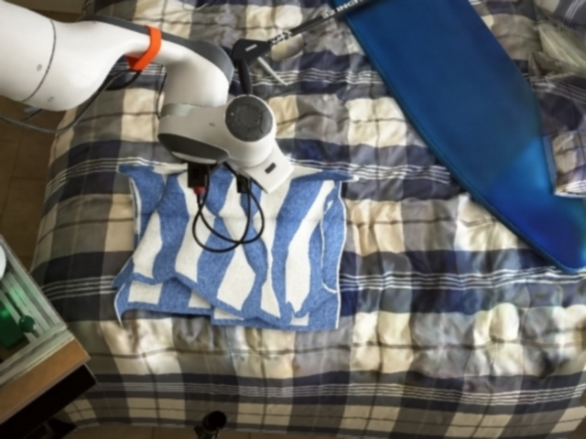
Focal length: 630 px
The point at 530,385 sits 1.51 meters from the camera.
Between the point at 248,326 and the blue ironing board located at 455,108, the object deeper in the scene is the blue ironing board located at 455,108.
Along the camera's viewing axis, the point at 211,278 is 1.41 meters out.
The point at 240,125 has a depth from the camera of 0.90 meters.
